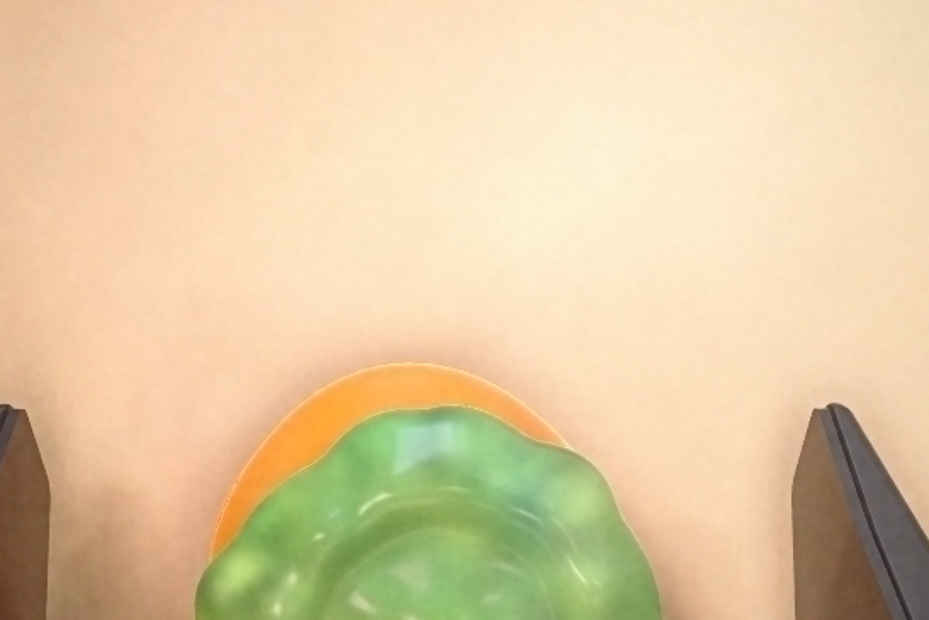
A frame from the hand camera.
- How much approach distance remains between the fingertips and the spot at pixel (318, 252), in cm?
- Roughly 2.3 cm ahead of the tips.
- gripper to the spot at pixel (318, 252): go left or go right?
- Left, I think.
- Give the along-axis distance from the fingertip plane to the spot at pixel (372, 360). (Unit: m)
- Estimated 0.015 m.
